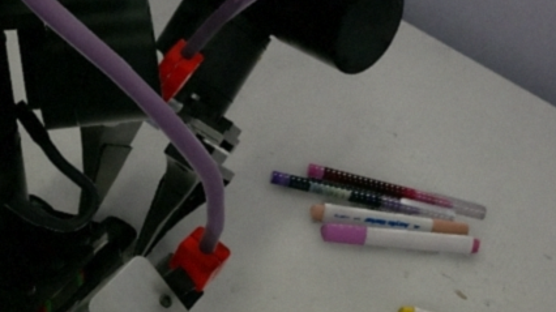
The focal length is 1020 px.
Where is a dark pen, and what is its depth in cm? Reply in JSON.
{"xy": [392, 206], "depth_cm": 75.2}
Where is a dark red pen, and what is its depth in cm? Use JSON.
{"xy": [392, 191], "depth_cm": 76.5}
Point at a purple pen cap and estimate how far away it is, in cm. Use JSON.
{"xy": [330, 229], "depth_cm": 70.7}
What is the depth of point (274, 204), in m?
0.725
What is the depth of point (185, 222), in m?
0.683
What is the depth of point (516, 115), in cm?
92.0
